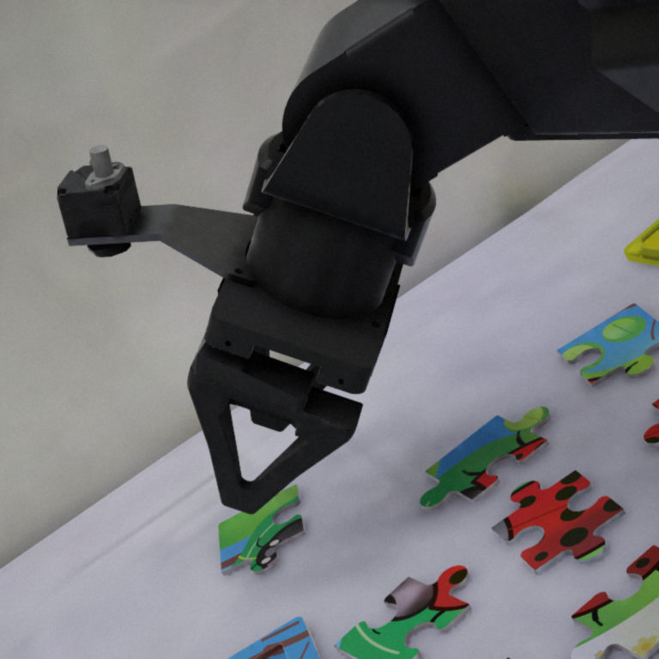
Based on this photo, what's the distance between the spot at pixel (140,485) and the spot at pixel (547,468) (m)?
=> 0.251 meters.
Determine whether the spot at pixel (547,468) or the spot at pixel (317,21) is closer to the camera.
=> The spot at pixel (547,468).
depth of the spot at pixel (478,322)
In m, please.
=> 0.848 meters.
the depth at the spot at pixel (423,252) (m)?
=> 0.915 meters.
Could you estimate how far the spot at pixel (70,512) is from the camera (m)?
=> 0.890 meters.
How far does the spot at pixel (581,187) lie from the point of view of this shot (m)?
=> 0.917 meters.
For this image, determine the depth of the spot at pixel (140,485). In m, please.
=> 0.881 meters.
